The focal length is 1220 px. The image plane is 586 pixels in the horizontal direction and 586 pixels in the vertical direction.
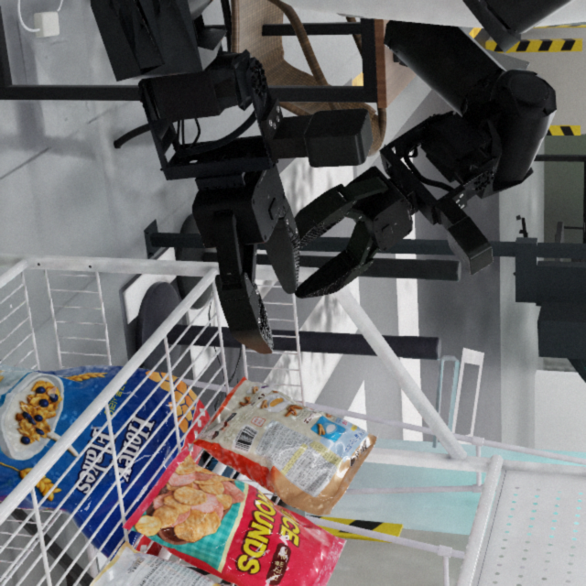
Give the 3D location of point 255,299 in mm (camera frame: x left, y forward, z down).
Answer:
(32, 1020, 6)

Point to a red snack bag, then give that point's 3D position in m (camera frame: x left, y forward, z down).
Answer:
(250, 550), at (0.045, 1.297, 0.274)

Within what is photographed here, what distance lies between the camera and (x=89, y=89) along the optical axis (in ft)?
8.767

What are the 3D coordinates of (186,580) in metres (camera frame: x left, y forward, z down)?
(0.109, 1.249, 0.295)

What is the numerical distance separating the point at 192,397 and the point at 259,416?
116mm

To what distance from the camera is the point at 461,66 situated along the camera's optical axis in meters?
1.403

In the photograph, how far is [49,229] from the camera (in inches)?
118.57

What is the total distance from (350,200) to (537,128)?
24.4 centimetres

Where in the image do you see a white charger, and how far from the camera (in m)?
[44,28], 2.890 m

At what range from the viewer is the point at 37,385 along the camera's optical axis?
4.819 ft

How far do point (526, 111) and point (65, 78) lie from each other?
76.01 inches

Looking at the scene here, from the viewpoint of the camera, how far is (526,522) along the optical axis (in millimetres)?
1422

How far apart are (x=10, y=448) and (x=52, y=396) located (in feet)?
0.322

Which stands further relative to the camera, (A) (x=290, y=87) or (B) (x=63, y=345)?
(B) (x=63, y=345)

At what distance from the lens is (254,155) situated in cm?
102.2

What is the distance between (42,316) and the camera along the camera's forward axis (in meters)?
2.994

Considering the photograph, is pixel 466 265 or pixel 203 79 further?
pixel 466 265

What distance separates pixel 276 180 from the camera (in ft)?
3.472

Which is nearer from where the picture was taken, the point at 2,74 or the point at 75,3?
the point at 2,74

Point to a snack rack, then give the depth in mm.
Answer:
(527,472), 1523 mm
